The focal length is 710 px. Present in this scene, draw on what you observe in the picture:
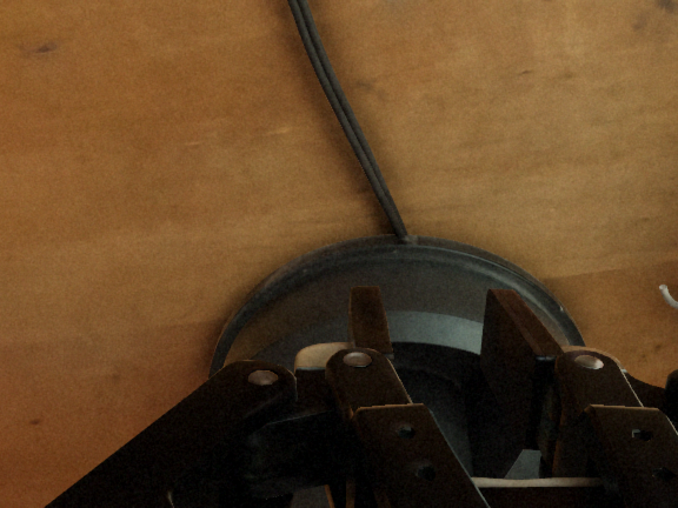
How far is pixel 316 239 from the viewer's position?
0.287 m

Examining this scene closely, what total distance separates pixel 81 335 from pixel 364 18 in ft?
0.614

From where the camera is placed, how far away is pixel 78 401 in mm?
338

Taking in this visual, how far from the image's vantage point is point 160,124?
0.266 metres

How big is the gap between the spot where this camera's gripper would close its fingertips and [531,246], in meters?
0.124

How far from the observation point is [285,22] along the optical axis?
0.804 ft

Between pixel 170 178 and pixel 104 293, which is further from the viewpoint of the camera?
pixel 104 293

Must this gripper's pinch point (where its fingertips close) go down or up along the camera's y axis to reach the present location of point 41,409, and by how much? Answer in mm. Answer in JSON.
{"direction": "down", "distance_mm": 57}

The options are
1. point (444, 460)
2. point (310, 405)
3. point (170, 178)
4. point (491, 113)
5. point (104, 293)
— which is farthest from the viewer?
point (104, 293)

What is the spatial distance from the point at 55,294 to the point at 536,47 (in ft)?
0.724

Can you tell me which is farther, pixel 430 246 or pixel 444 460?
pixel 430 246

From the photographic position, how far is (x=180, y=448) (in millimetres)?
99

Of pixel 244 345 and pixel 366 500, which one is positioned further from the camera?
pixel 244 345

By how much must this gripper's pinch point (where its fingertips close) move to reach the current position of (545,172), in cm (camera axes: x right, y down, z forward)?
(5.6, -4.9, 9.3)

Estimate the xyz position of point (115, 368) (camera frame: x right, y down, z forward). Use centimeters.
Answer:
(-10.3, 5.3, 32.7)

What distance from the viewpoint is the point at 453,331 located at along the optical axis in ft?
0.789

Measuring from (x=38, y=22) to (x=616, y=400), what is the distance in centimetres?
22.9

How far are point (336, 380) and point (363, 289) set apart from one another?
0.157ft

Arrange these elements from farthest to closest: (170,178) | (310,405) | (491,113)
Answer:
(170,178) > (491,113) > (310,405)

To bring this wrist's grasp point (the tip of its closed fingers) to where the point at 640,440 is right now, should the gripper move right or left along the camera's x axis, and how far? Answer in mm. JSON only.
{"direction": "right", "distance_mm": 20}

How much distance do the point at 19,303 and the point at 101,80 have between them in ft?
0.373

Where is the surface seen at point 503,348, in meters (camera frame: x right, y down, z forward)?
(0.036, 0.021, 0.155)

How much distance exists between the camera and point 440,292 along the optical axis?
0.255 meters

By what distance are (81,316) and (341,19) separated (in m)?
0.173

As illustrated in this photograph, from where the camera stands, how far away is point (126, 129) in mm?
268

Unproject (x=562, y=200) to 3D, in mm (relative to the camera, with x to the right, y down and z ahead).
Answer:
(86, -21, 272)

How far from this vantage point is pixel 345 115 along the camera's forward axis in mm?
251
